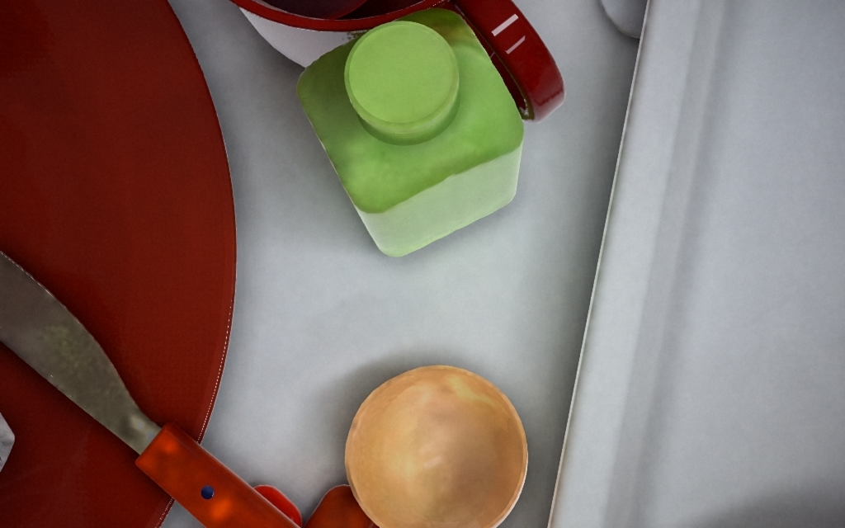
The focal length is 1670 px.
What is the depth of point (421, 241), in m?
0.428
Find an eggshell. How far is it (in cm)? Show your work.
Position in the image: (453, 474)
Edges: (345, 446), (527, 446)
Apparent size = 527 − 345 = 182 px
Real size ≈ 4.5 cm
Distance = focal length × real size ÷ apparent size = 1670 × 4.5 ÷ 182 = 41.3 cm
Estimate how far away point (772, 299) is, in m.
0.432
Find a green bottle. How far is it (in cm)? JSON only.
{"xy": [390, 109], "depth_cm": 32.3}
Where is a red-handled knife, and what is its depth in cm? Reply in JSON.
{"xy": [206, 497], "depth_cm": 40.4}
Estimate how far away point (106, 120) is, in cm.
43.2
